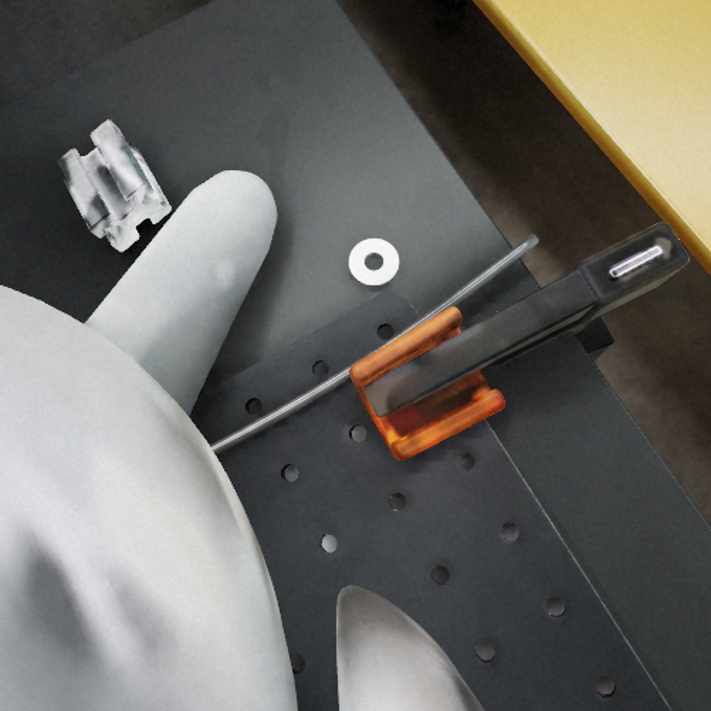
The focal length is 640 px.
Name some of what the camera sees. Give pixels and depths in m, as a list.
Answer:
- washer (366, 246): 0.235 m
- thin grey metal rod (514, 256): 0.219 m
- slotted block (118, 180): 0.219 m

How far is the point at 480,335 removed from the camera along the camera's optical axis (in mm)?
193

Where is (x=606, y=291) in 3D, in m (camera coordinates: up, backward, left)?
(0.018, -0.185, -0.072)

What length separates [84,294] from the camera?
23.7cm

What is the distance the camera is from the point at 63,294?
0.238 metres

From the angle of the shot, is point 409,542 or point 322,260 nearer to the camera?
point 409,542

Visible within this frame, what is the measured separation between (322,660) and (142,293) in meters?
0.122

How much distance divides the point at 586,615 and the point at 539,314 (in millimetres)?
92

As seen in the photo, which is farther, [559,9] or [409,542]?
[559,9]

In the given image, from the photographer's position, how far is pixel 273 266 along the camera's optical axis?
237mm

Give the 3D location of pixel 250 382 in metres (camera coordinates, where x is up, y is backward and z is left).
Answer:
(-0.009, -0.216, 0.035)

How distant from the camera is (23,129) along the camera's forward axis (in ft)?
0.840

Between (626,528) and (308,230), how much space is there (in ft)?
0.494

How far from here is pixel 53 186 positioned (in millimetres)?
249

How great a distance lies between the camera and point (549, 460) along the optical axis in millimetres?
216

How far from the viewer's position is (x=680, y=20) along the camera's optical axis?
231mm

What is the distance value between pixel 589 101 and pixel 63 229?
0.197 metres

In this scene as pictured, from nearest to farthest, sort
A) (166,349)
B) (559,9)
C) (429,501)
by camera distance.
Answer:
(166,349) < (429,501) < (559,9)
